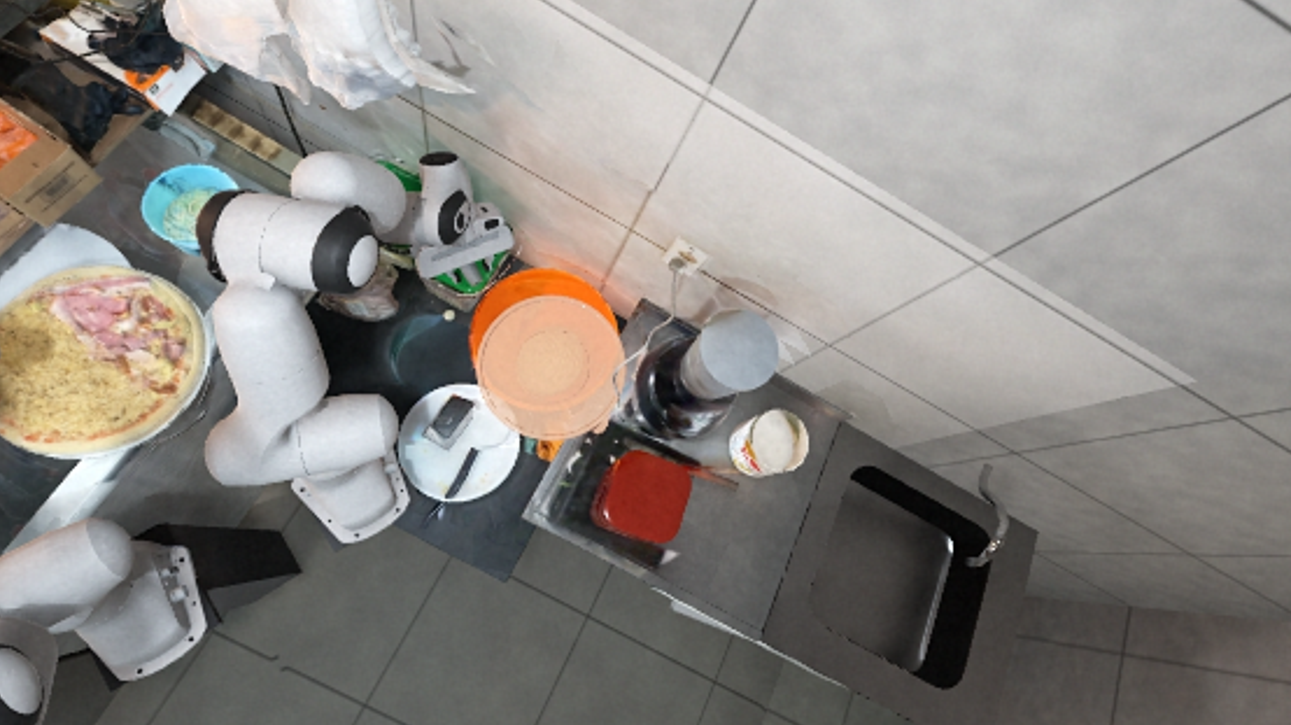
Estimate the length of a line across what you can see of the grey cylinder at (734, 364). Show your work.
Real size ~ 14.5 cm
Edges: (701, 331), (757, 386)
Size in the image = sqrt((757 - 701)**2 + (386 - 331)**2) = 78 px
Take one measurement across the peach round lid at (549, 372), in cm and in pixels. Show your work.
Real size ~ 32.1 cm
Edges: (549, 296), (549, 440)
Size in the image = 440 - 296 = 144 px
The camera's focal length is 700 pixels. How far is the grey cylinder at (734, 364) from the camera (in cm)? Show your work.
Distance from the camera = focal length * real size / size in the image = 700 * 14.5 / 78 = 130.1 cm
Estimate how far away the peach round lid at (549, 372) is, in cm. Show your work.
Distance from the camera = focal length * real size / size in the image = 700 * 32.1 / 144 = 156.0 cm
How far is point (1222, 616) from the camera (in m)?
1.73
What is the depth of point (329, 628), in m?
2.01
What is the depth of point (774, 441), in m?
1.61
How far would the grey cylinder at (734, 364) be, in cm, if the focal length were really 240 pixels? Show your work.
Distance from the camera = focal length * real size / size in the image = 240 * 14.5 / 78 = 44.6 cm
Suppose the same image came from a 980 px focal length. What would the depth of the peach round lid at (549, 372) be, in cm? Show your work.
Distance from the camera = focal length * real size / size in the image = 980 * 32.1 / 144 = 218.5 cm
